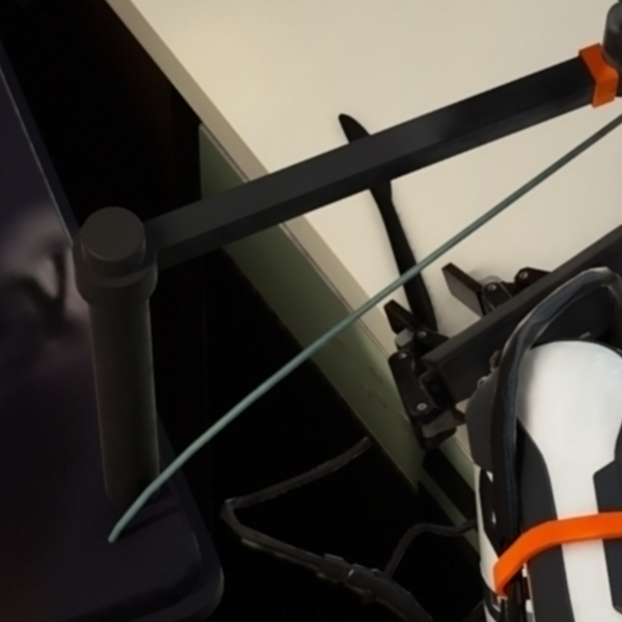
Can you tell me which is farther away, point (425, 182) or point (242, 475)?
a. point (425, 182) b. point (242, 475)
b
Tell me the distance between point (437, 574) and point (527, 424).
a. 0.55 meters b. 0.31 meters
a
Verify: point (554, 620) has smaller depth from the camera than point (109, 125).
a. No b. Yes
b
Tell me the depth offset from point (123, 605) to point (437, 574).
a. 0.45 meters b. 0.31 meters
b
